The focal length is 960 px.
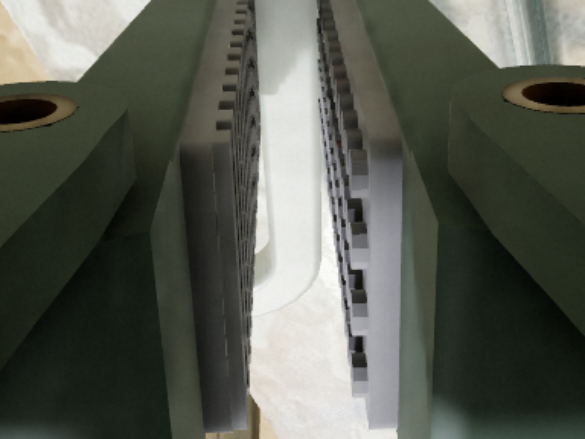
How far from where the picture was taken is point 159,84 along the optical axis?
6.7 cm

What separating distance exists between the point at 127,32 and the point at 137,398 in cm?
4.2

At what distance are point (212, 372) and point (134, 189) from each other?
19mm

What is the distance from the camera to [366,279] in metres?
0.07

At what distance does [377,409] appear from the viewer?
66 mm

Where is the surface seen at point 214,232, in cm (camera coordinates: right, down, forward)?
(-0.5, 0.1, 6.0)

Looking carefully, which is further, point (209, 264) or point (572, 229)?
point (209, 264)

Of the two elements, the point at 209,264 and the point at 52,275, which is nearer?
the point at 52,275

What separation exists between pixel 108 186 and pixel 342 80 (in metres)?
0.04

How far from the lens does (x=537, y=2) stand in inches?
9.50

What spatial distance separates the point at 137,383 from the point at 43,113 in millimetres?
15

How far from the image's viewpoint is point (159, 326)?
0.05 meters

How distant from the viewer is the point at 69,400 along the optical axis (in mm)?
48

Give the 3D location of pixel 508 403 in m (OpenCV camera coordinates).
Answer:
(0.011, 0.009, 0.048)

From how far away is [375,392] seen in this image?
0.07 m

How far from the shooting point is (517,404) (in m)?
0.05

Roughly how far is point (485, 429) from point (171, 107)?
0.094 ft

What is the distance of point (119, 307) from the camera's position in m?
0.05

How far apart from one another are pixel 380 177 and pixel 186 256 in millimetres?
13

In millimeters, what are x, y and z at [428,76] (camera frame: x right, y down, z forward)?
(9, -10, 67)
